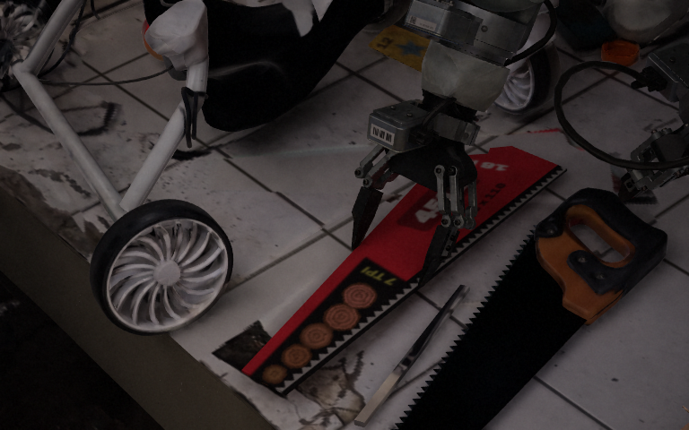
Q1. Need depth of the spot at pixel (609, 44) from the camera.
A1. 1.62 meters, roughly.

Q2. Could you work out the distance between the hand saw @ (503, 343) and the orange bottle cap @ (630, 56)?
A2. Looks like 0.48 meters.

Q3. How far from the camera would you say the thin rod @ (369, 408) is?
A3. Looks like 1.20 meters.

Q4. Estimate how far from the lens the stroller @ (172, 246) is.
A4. About 1.26 meters from the camera.

